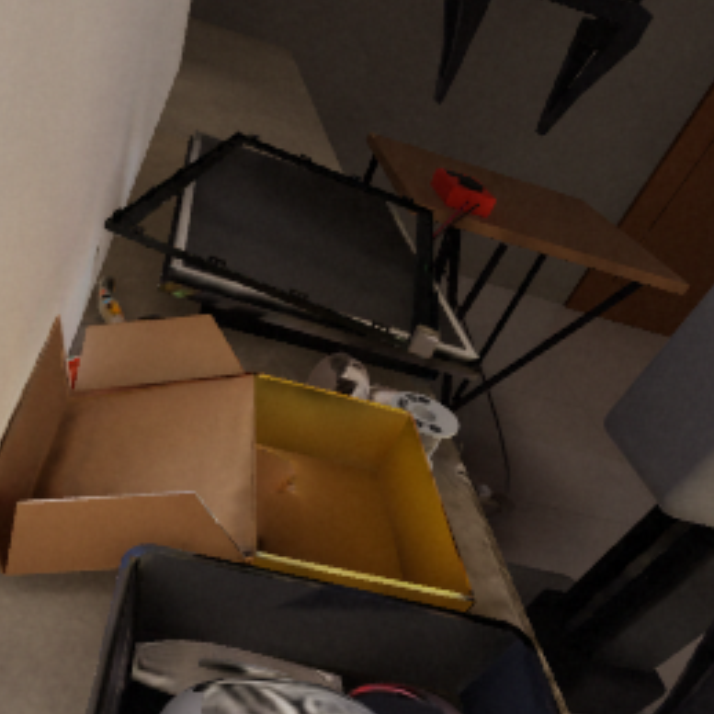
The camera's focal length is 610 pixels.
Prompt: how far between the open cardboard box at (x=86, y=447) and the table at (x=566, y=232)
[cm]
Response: 123.5

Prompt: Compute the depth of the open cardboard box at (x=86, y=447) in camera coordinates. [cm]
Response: 35.2

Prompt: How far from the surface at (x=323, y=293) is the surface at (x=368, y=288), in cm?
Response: 6.9

